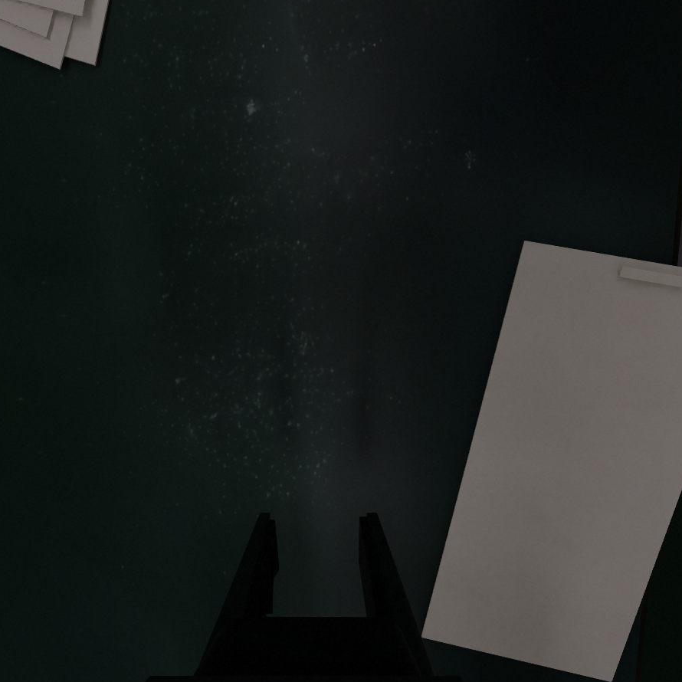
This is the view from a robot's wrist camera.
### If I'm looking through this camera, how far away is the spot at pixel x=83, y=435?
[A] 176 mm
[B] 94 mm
[A] 176 mm

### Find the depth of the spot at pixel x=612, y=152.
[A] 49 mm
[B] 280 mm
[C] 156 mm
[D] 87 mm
[C] 156 mm

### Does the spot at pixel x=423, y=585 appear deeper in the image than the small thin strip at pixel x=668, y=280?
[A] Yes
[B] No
[A] Yes

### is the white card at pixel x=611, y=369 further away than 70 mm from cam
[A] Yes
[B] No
[A] Yes

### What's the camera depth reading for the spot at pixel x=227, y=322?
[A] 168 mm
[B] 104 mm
[A] 168 mm

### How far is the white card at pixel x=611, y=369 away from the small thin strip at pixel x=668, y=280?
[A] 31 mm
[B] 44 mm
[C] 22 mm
[B] 44 mm

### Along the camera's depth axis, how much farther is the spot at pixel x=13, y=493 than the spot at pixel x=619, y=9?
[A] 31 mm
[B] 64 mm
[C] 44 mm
[A] 31 mm

